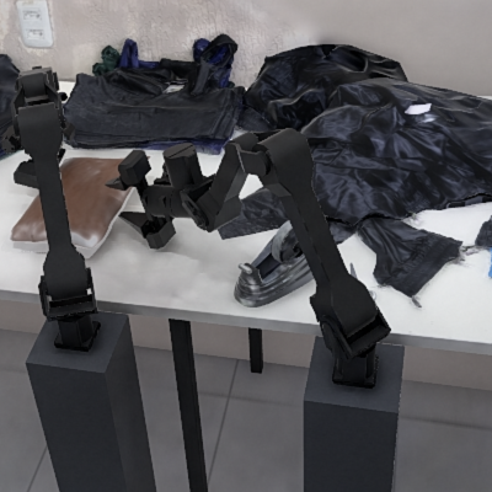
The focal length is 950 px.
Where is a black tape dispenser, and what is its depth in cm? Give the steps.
Position in the image: (256, 289)
Endpoints: (257, 255), (282, 297)
Apparent span = √((282 − 257)² + (297 − 255)²) = 49 px
Real span ≈ 8.4 cm
Depth = focal length × real span ÷ apparent span = 950 × 8.4 ÷ 49 = 162.9 cm
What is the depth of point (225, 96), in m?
2.04
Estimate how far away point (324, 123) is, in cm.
179.6
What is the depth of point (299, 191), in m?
1.38
